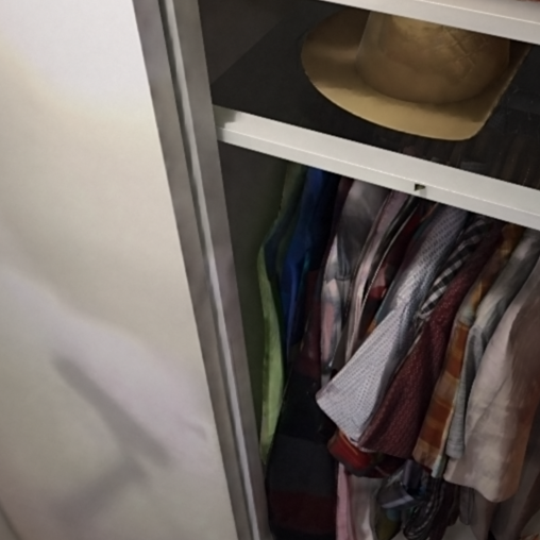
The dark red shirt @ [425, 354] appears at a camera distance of 105.2 centimetres.
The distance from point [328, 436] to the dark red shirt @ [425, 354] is 29.0 centimetres.
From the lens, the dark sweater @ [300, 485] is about 136.5 centimetres away.
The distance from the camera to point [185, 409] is 118.1 centimetres.
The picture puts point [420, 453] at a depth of 113.5 centimetres.
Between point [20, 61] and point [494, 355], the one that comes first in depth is point [20, 61].
